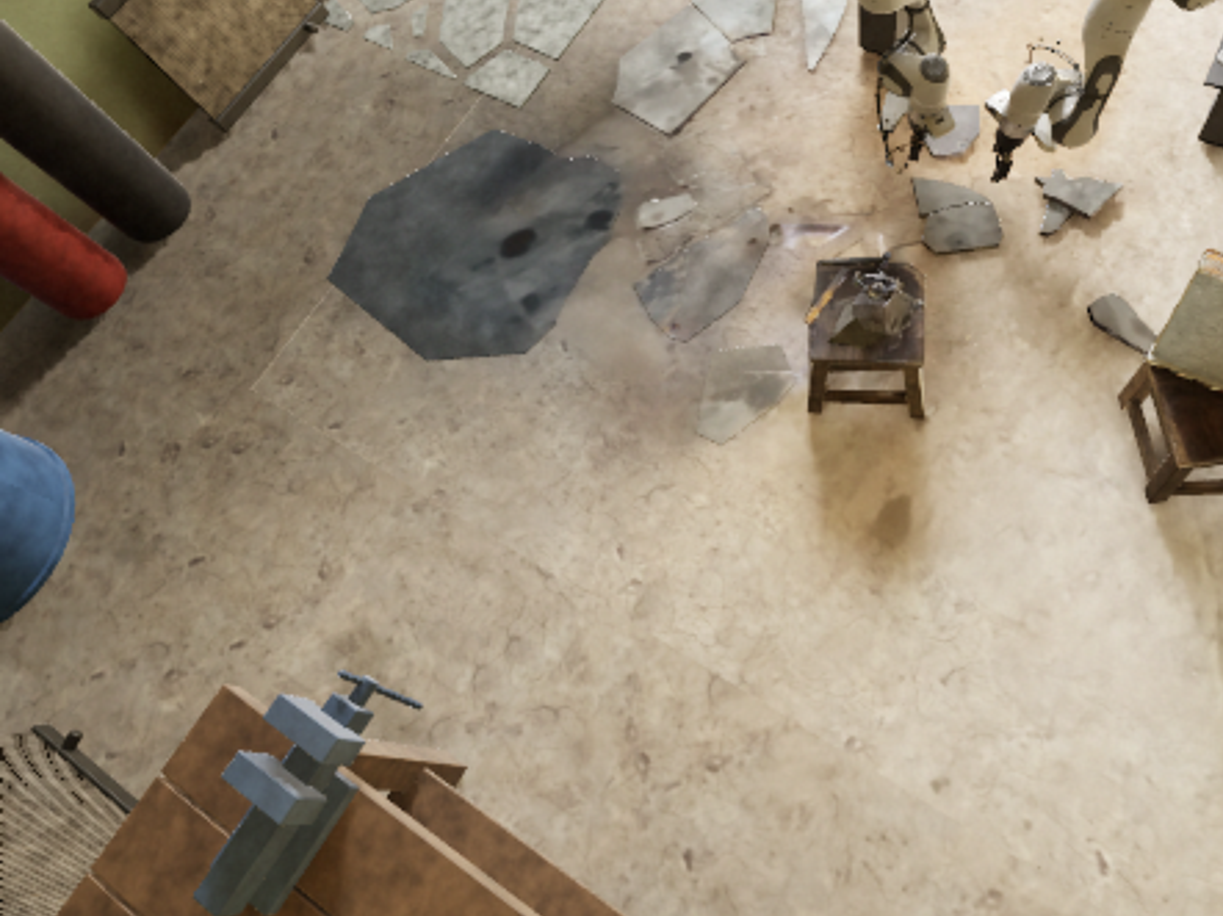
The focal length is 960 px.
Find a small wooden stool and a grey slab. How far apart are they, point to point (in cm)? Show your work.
Small wooden stool: pixel (1193, 438), depth ≈ 195.4 cm
Grey slab: pixel (756, 12), depth ≈ 290.9 cm
Gap in the image plane ≈ 152.8 cm
Depth gap = 290.9 − 195.4 = 95.5 cm
Distance = √(gap in the image plane² + depth gap²) = √(152.8² + 95.5²) = 180.2 cm
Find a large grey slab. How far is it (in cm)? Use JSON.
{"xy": [690, 76], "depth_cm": 285.2}
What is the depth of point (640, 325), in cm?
256.1
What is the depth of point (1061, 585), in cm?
213.5
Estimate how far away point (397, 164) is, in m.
2.911
